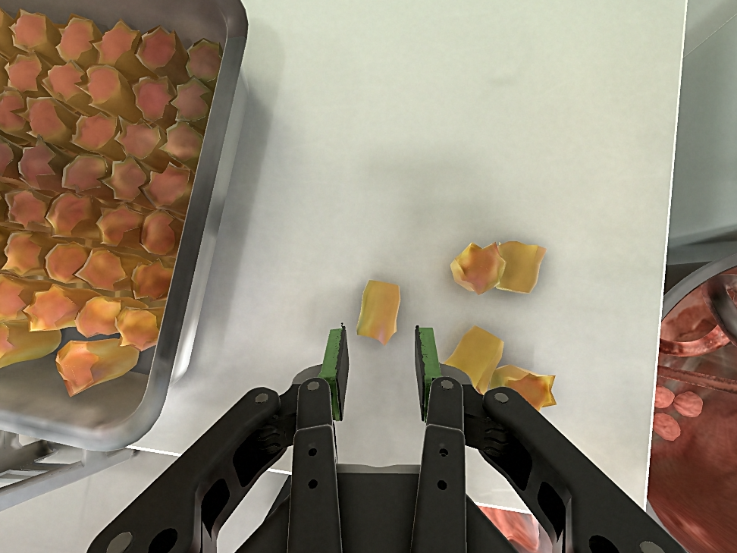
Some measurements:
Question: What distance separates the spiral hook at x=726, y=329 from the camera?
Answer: 420mm.

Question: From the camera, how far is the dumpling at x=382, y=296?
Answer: 200mm.

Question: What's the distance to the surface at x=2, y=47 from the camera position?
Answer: 229mm.

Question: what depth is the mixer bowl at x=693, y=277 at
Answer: 384mm.

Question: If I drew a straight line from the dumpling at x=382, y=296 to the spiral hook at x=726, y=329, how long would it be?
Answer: 545mm.

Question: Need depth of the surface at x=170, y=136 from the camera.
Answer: 207mm.

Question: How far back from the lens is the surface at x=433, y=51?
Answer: 239mm.

